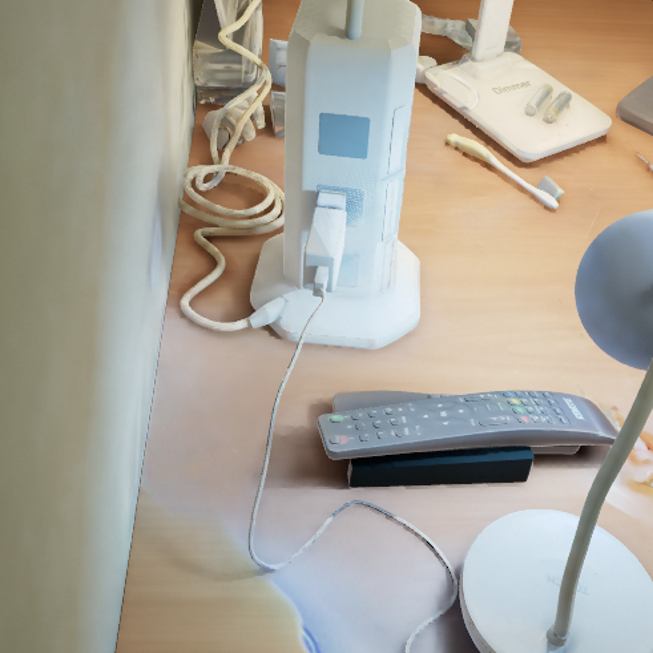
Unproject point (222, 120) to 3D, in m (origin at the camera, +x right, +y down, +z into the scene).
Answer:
(-0.106, -0.210, 0.923)

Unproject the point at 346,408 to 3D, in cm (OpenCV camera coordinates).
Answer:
(1.5, 6.0, 67.2)

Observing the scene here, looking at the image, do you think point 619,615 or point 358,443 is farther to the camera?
point 358,443

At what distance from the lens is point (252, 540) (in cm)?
58.4

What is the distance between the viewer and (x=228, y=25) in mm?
886

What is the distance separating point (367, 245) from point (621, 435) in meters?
0.29

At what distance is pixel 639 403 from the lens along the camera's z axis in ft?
1.45

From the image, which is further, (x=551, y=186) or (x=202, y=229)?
(x=551, y=186)

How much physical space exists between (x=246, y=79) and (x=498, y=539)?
563 millimetres

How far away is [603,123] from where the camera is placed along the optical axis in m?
0.96

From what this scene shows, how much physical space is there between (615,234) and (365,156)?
19.9 cm

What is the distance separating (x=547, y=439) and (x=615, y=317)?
0.16 metres

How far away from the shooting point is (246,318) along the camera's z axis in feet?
2.42

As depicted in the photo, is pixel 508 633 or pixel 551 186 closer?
pixel 508 633

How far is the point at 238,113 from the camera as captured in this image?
0.91 meters

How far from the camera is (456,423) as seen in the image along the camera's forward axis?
2.073 feet

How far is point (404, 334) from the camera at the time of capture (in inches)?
29.59
